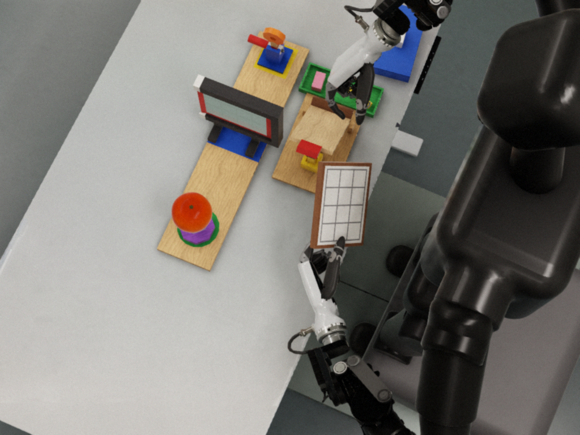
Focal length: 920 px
The orange at (187, 214) is at a depth of 1.63 m.
The estimated distance from the board at (348, 213) to the stand at (269, 53) is 0.40 m.
The spot at pixel (557, 9) has a depth from the camera of 1.41 m.
The estimated depth of the spot at pixel (428, 134) from the camera is 2.56 m.
Relative to the camera, the spot at pixel (418, 409) sits at a depth of 1.32 m.
Seen from the camera, the board at (348, 213) lies at a depth of 1.62 m.
From the lens, the spot at pixel (117, 24) is about 2.65 m away.
The distance between the lens and the stand at (269, 53) is 1.82 m.
